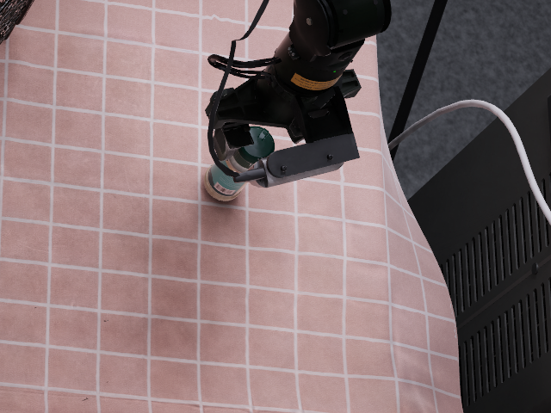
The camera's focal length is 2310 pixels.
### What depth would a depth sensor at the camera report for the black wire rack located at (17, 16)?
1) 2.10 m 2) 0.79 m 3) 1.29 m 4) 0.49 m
1)

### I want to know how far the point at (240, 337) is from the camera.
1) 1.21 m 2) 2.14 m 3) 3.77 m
2)

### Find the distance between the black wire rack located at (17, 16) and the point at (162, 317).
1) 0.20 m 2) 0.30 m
2)

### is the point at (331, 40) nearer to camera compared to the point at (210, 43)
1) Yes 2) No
1)

